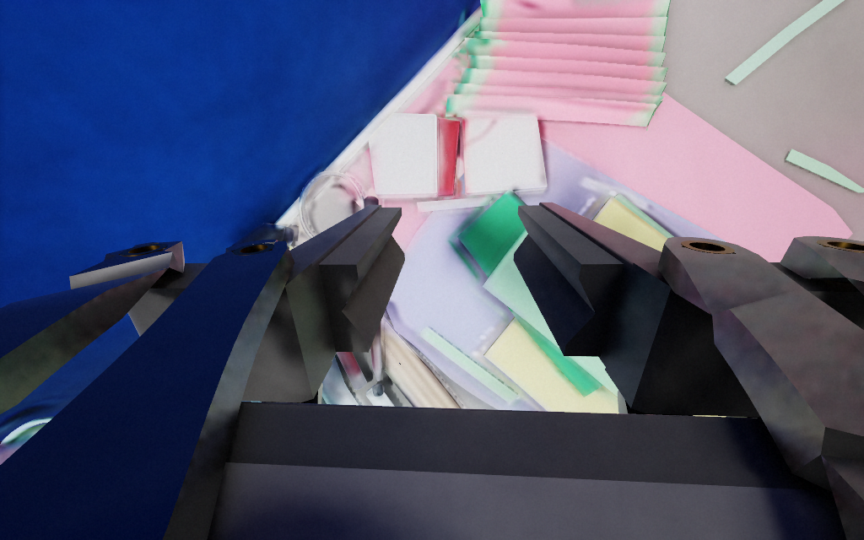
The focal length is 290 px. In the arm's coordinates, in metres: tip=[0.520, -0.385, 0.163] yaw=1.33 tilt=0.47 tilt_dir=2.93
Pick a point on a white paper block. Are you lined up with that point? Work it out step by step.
White paper block: at (510, 159)
Where the gripper would land: (457, 260)
Error right in the picture ≈ 0.040 m
Error up in the picture ≈ 0.074 m
Picture right, in the arm's axes = (cos(yaw), sin(yaw)) = (cos(1.33), sin(1.33)) = (0.238, 0.971)
Picture up, in the arm's axes = (-sin(yaw), cos(yaw)) = (-0.971, 0.238)
Move = error right × picture right + error up × picture up = 0.040 × (0.238, 0.971) + 0.074 × (-0.971, 0.238) = (-0.062, 0.056) m
Goal = tip + move = (0.520, -0.385) + (-0.062, 0.056) = (0.458, -0.329) m
Length of the move = √((-0.062)² + 0.056²) = 0.084 m
Lined up (within 0.02 m)? 0.084 ≥ 0.02, so no
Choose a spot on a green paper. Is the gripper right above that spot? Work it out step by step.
Green paper: at (492, 228)
Where the gripper would land: (457, 260)
Error right in the picture ≈ 0.025 m
Error up in the picture ≈ 0.023 m
Picture right, in the arm's axes = (cos(yaw), sin(yaw)) = (cos(1.33), sin(1.33)) = (0.238, 0.971)
Picture up, in the arm's axes = (-sin(yaw), cos(yaw)) = (-0.971, 0.238)
Move = error right × picture right + error up × picture up = 0.025 × (0.238, 0.971) + 0.023 × (-0.971, 0.238) = (-0.016, 0.030) m
Goal = tip + move = (0.520, -0.385) + (-0.016, 0.030) = (0.504, -0.355) m
Length of the move = √((-0.016)² + 0.030²) = 0.034 m
Lined up (within 0.02 m)? 0.034 ≥ 0.02, so no
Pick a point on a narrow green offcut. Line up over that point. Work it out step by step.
Narrow green offcut: at (444, 346)
Where the gripper would land: (457, 260)
Error right in the picture ≈ -0.009 m
Error up in the picture ≈ -0.063 m
Picture right, in the arm's axes = (cos(yaw), sin(yaw)) = (cos(1.33), sin(1.33)) = (0.238, 0.971)
Picture up, in the arm's axes = (-sin(yaw), cos(yaw)) = (-0.971, 0.238)
Move = error right × picture right + error up × picture up = -0.009 × (0.238, 0.971) + (-0.063) × (-0.971, 0.238) = (0.059, -0.024) m
Goal = tip + move = (0.520, -0.385) + (0.059, -0.024) = (0.579, -0.409) m
Length of the move = √(0.059² + (-0.024)²) = 0.064 m
Lined up before the move (within 0.02 m)? 0.064 ≥ 0.02, so no
